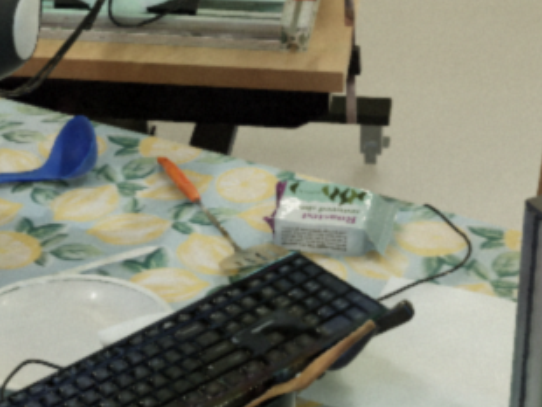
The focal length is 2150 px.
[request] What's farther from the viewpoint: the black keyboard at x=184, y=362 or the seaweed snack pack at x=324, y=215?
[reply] The seaweed snack pack
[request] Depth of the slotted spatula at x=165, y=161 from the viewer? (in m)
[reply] 2.4 m
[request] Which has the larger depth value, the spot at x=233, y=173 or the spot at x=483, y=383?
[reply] The spot at x=233, y=173
